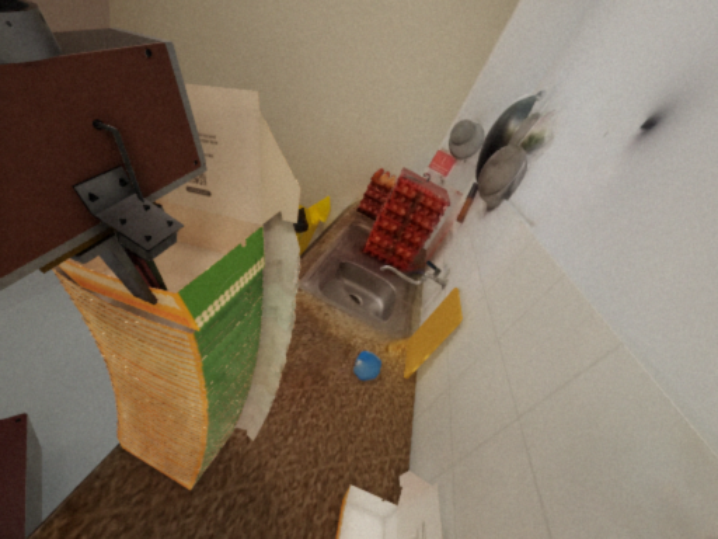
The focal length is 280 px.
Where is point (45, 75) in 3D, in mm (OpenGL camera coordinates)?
(-138, 85, -125)

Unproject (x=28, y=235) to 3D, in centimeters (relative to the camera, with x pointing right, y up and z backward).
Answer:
(-16.0, 1.7, -13.8)

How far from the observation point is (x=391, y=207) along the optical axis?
145.2 centimetres

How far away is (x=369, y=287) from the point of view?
1493mm

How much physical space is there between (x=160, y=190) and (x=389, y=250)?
1.395 meters

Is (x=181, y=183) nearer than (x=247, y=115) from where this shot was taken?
Yes

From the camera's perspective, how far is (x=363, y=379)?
898 mm

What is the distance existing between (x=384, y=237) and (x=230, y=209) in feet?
4.111

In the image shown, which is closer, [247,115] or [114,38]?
[114,38]

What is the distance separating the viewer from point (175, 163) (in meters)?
0.200

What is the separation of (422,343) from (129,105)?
3.223ft

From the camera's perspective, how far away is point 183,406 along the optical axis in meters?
0.378

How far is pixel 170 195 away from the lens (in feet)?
1.091

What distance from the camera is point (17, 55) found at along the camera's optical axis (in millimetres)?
115

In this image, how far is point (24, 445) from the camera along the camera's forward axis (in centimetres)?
87.4

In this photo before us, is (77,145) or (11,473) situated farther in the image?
(11,473)

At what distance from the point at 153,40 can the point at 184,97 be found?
0.030 m
